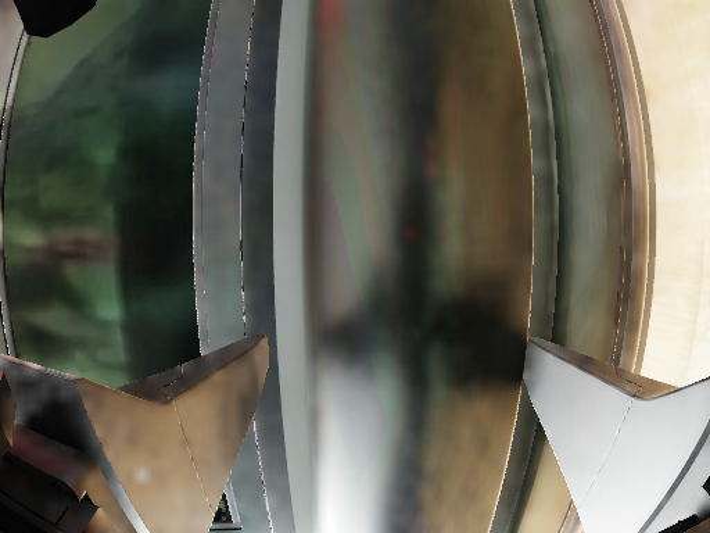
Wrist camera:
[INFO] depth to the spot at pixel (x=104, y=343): 0.362 m
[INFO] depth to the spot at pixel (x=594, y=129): 0.116 m
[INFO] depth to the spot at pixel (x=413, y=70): 0.088 m
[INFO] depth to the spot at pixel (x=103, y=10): 0.310 m
